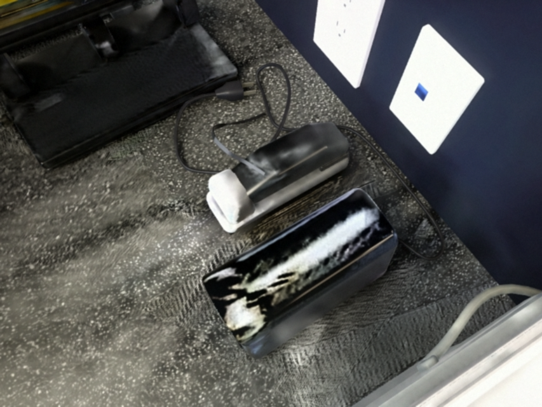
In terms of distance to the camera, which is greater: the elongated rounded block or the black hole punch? the black hole punch
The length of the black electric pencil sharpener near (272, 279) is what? 163 mm
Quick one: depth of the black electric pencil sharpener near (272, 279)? 338 mm
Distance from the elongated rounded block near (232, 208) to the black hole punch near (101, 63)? 268 mm
